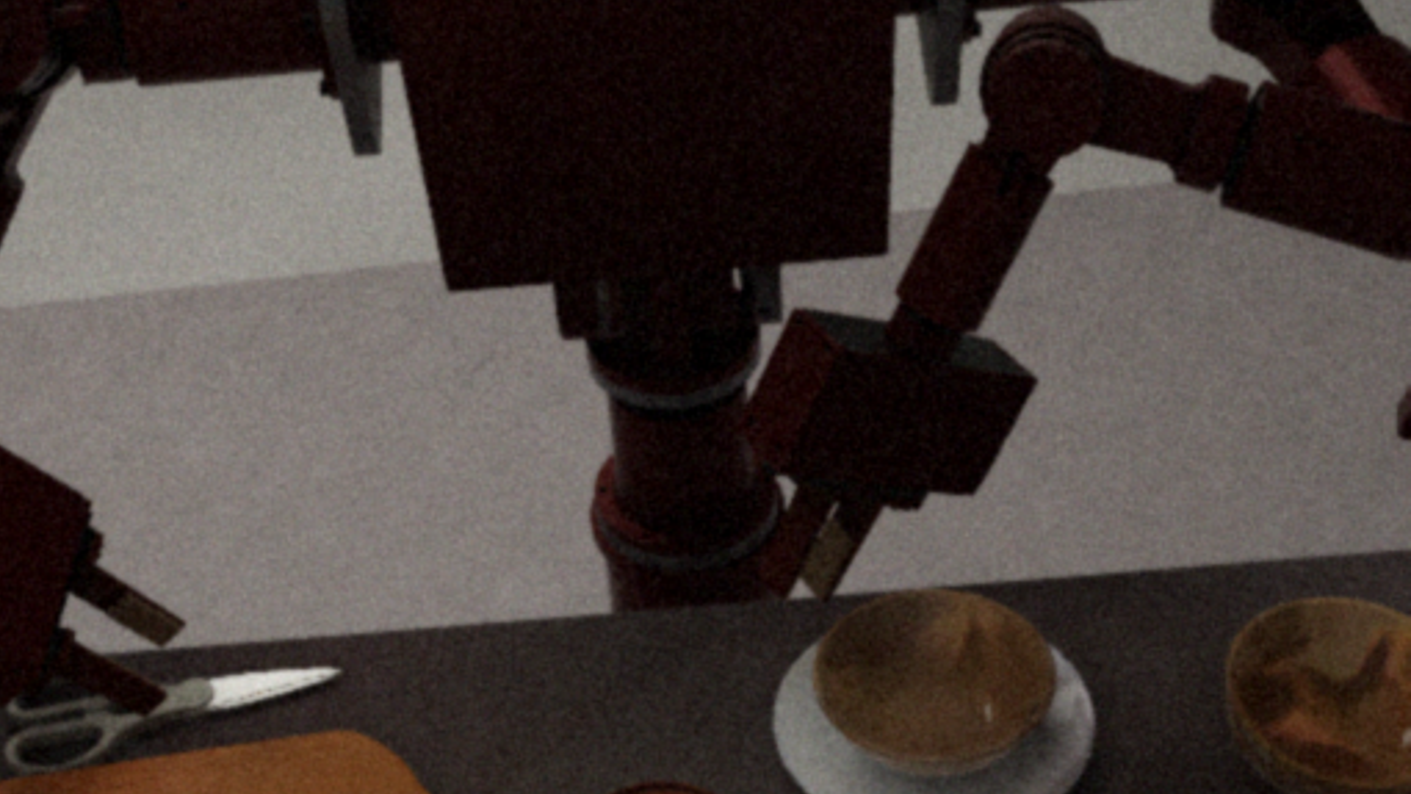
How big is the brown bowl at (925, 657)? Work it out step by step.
Physical size ≈ 13.1 cm
Edges: (813, 681), (1056, 681)
Apparent size = 1056 − 813 = 243 px
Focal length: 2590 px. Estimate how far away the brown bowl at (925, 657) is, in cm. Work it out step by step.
Distance from the camera = focal length × physical size / apparent size = 2590 × 13.1 / 243 = 139.6 cm
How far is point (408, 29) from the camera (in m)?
1.469
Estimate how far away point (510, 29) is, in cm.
147.1
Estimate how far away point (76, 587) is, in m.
1.515
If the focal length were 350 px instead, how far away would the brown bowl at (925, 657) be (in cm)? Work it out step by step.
Distance from the camera = focal length × physical size / apparent size = 350 × 13.1 / 243 = 18.9 cm
